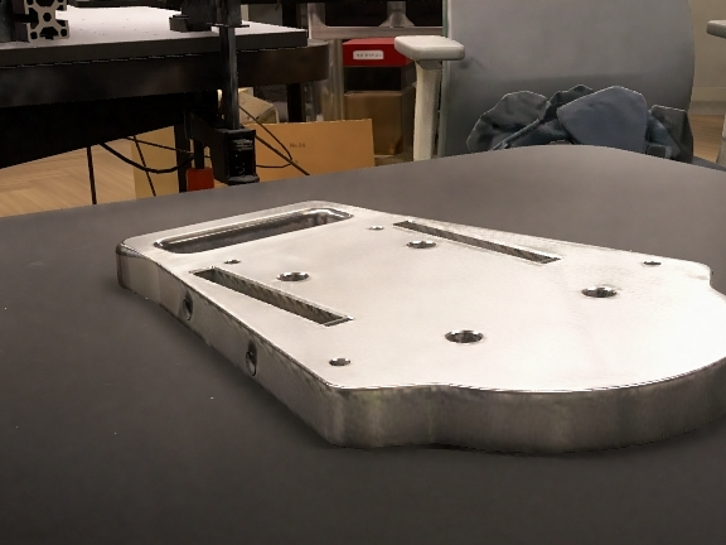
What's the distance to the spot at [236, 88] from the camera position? 755 millimetres
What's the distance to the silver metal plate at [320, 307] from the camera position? 420 millimetres
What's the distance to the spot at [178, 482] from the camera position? 329 millimetres
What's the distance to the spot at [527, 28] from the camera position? 2159 millimetres
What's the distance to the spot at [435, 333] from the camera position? 386 millimetres
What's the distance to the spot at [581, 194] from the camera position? 674 millimetres
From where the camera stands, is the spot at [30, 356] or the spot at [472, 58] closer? the spot at [30, 356]
